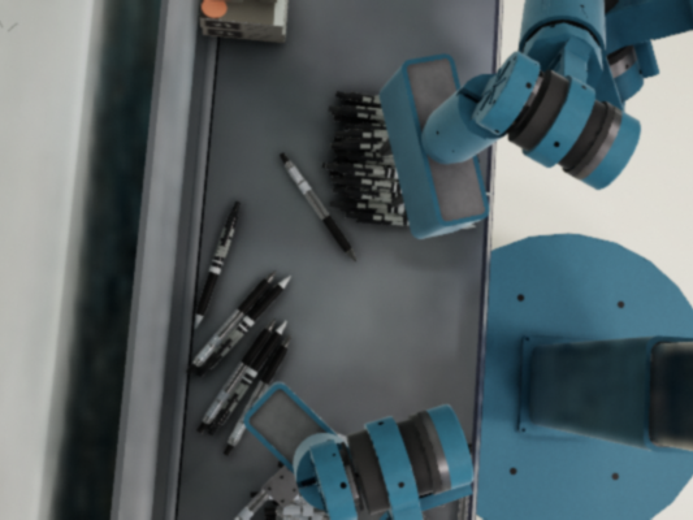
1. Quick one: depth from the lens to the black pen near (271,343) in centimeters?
105.0 cm
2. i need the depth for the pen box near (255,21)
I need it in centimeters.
103.7 cm
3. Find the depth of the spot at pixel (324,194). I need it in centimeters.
108.2 cm
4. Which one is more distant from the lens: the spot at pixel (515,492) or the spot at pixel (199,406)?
the spot at pixel (515,492)
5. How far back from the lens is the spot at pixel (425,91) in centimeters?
82.5 cm
